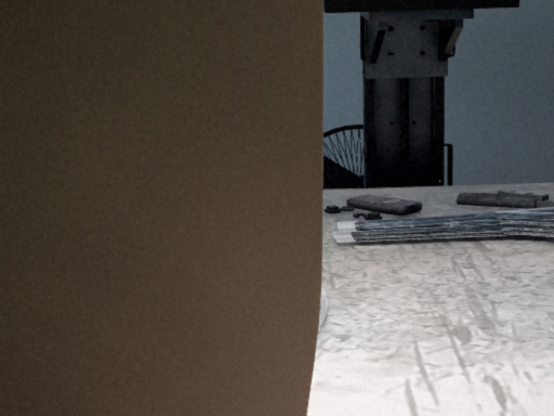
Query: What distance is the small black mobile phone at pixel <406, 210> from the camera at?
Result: Approx. 167.6 cm.
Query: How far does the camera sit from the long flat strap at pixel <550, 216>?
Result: Approx. 157.3 cm.
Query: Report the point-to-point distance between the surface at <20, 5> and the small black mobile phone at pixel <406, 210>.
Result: Approx. 112.9 cm.
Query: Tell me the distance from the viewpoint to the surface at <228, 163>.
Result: Approx. 62.6 cm.
